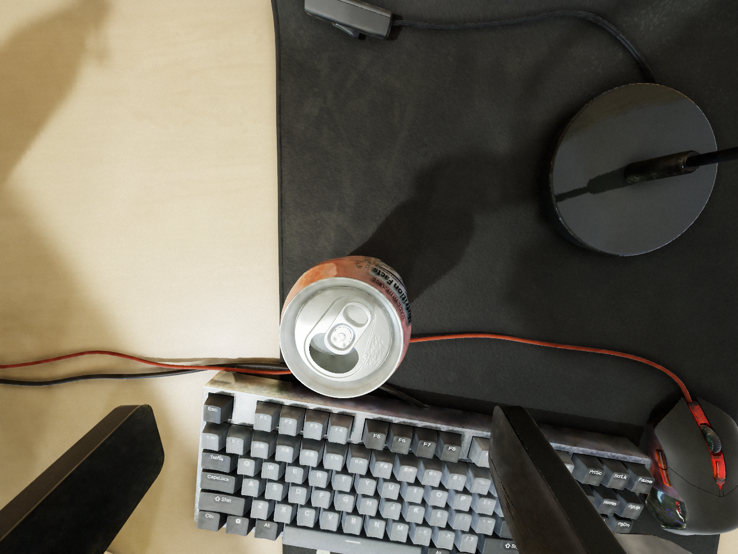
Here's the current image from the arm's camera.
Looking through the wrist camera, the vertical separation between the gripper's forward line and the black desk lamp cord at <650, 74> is 14.2 cm up.
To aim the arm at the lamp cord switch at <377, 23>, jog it 1.7 cm right and 16.9 cm up.
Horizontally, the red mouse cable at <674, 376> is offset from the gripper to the right.
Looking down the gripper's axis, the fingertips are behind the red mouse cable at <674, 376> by 13.3 cm.
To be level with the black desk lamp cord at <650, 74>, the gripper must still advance 18.0 cm.
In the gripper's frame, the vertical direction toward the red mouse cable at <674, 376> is down.
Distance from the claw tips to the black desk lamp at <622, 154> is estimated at 26.1 cm.
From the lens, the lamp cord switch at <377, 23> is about 20.0 cm away.
